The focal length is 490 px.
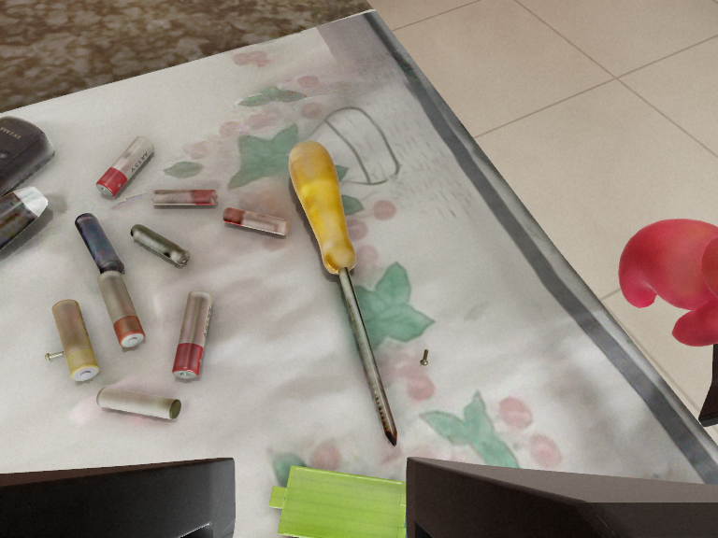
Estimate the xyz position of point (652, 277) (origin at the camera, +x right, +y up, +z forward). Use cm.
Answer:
(10.5, -0.3, 17.6)

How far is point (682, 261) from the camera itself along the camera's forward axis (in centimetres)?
16.4

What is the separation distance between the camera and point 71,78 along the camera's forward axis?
0.420 meters

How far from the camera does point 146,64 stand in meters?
0.426

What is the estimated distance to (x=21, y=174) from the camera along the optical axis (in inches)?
13.88

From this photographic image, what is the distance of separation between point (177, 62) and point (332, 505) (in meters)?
0.378

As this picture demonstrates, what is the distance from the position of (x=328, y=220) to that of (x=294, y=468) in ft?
0.457

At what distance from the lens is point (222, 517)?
0.289 feet

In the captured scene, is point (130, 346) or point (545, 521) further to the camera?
point (130, 346)

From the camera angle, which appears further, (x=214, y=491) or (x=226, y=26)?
(x=226, y=26)

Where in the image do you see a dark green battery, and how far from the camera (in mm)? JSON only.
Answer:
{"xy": [150, 239], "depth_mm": 311}

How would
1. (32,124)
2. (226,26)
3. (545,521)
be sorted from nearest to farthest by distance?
(545,521), (32,124), (226,26)

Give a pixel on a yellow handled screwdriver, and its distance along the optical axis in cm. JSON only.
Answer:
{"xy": [315, 179], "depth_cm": 30.8}

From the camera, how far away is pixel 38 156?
0.357 m

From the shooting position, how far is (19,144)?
0.348m

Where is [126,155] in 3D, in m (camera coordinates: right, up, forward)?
(-0.163, 0.080, 0.347)

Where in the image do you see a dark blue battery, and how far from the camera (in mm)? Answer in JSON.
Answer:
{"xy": [102, 245], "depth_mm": 306}

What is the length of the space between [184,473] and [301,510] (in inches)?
7.14

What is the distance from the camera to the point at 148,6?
1.559 feet
